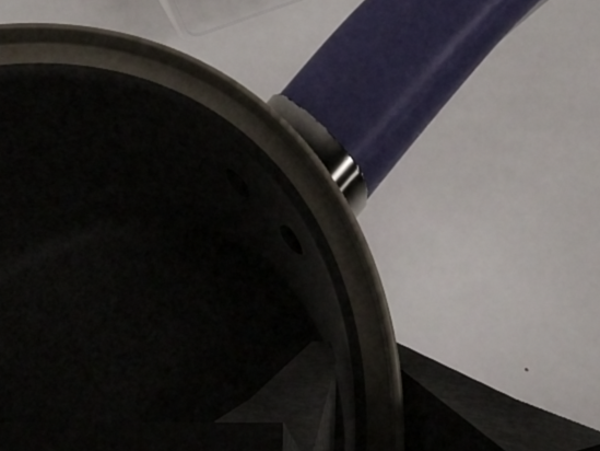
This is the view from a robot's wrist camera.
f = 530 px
Checking: how far is the surface at <585, 33> from the surface at <314, 256>? Answer in a sentence.
A straight line from the surface at <585, 33> to the surface at <314, 256> would be 39.0 cm long.
i need the depth for the surface at <220, 136>
Answer in a sentence.
The surface at <220, 136> has a depth from the camera of 12.3 cm.
What's the z-distance of the surface at <585, 33> from the camera? Answer in a sentence.
The picture puts the surface at <585, 33> at a depth of 40.8 cm.
From where this photo was taken, how far away is the surface at <314, 256>? Answer in a sentence.
The surface at <314, 256> appears at a camera distance of 11.5 cm.
